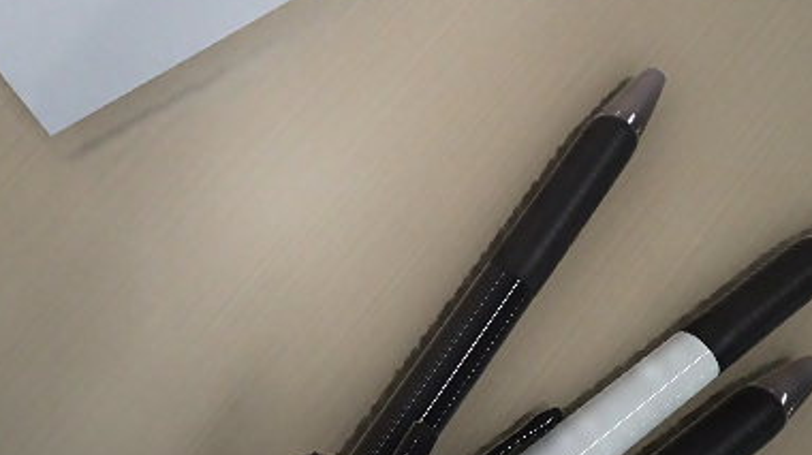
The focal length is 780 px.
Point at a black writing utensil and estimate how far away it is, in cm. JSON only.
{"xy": [409, 441], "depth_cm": 12.7}
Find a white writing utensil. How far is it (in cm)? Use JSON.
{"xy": [787, 280], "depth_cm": 15.7}
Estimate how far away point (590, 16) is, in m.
0.16
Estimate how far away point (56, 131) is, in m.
0.13
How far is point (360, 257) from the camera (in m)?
0.14
